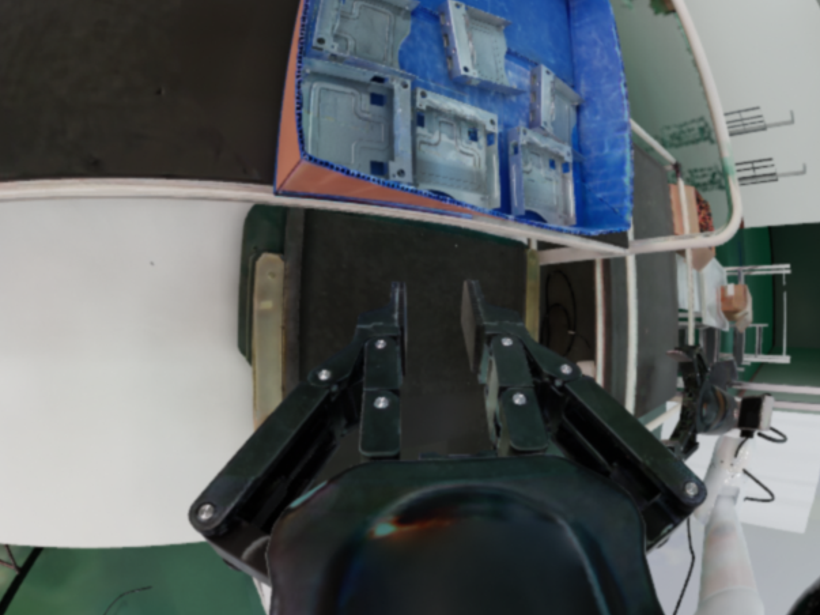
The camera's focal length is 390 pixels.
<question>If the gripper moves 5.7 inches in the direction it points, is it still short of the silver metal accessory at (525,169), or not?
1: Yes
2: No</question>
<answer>1</answer>
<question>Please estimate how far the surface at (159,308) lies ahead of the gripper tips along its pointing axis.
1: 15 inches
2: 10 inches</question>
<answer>2</answer>
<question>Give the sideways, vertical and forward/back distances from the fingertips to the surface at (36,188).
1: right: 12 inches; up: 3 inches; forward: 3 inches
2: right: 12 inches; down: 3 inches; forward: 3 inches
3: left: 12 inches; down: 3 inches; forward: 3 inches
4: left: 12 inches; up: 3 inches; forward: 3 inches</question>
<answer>4</answer>
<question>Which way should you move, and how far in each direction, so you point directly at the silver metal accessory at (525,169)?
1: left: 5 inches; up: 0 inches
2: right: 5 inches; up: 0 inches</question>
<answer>2</answer>
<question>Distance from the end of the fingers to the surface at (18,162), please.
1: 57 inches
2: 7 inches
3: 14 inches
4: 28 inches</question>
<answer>3</answer>
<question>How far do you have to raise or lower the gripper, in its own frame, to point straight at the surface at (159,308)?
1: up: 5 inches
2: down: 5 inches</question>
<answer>2</answer>
